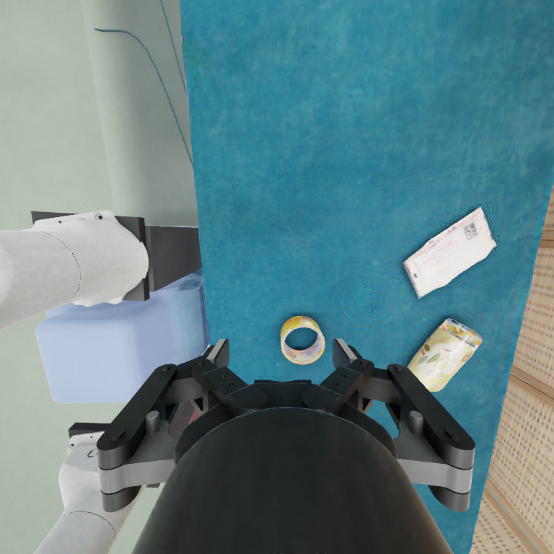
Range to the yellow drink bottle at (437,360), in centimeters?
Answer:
45.2 cm
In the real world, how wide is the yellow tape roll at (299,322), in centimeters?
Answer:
8.9 cm
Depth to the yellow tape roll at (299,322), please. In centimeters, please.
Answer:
45.2 cm
